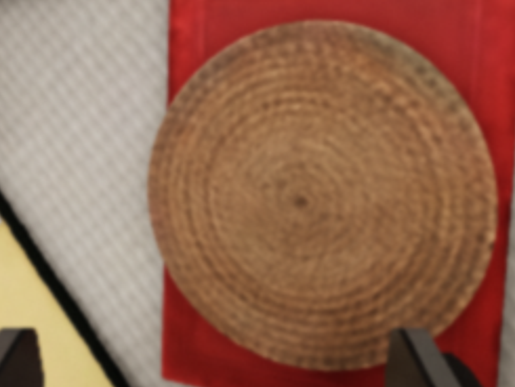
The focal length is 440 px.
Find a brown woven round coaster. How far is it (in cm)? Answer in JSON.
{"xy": [314, 123], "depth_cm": 19.6}
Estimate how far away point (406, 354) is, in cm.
9.7
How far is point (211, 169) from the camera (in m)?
0.21
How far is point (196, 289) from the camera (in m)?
0.22
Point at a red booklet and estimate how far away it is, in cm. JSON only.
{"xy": [450, 7], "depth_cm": 18.1}
